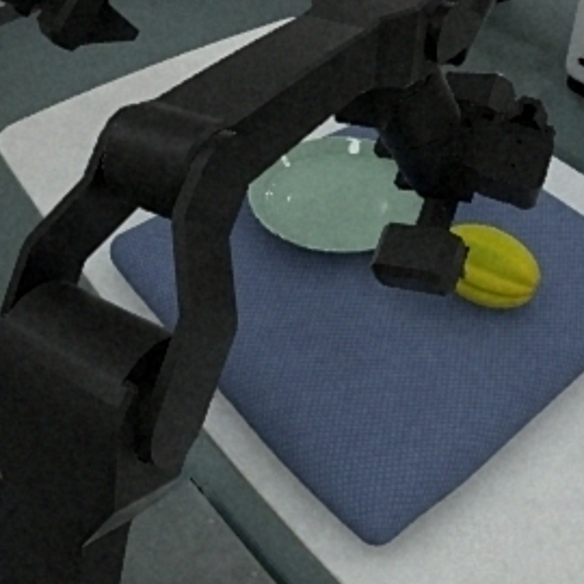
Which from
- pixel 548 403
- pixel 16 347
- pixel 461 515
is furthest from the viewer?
pixel 548 403

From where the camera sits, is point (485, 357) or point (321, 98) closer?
point (321, 98)

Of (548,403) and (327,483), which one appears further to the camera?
(548,403)

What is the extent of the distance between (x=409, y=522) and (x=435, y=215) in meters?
0.24

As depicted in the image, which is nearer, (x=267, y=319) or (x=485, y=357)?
(x=485, y=357)

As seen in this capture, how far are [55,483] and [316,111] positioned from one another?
0.19 meters

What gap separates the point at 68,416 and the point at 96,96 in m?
0.92

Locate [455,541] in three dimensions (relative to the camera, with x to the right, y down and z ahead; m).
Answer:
(0.129, 0.204, 0.541)

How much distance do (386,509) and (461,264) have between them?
0.20 m

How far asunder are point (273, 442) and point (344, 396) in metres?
0.07

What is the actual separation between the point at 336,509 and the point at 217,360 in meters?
0.33

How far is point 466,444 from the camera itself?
55.6 cm

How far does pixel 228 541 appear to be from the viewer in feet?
4.29

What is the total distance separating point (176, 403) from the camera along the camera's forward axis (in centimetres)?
23.7

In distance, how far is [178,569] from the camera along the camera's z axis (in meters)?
1.27

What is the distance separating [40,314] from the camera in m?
0.25

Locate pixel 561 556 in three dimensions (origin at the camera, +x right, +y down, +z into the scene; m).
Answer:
(0.215, 0.219, 0.522)

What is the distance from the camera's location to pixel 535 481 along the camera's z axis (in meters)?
0.57

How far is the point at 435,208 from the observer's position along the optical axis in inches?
19.60

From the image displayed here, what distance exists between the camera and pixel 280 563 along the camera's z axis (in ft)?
4.19

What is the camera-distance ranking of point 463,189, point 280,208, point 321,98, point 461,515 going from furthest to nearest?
1. point 280,208
2. point 461,515
3. point 463,189
4. point 321,98

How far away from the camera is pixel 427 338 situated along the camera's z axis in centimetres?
62.9

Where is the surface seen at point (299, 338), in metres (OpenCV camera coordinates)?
(0.007, 0.042, 0.635)
